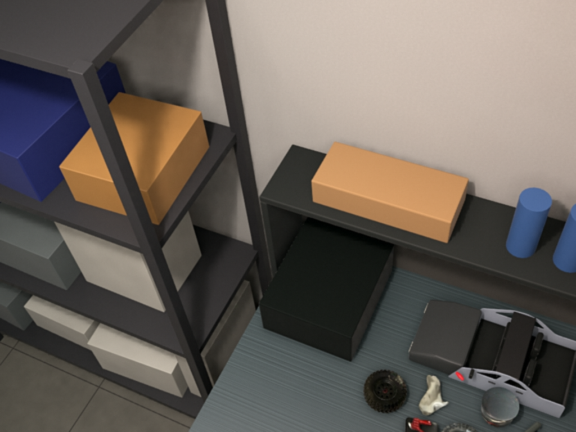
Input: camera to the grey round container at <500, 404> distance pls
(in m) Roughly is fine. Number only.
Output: 1.5
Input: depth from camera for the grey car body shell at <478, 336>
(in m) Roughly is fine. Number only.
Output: 1.7
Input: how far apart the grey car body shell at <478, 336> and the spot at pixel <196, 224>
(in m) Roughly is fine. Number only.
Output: 1.0
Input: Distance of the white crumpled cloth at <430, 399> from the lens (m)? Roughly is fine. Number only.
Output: 1.6
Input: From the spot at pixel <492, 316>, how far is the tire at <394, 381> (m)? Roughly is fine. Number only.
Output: 0.3
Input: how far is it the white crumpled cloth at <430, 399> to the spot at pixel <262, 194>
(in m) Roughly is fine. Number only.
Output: 0.6
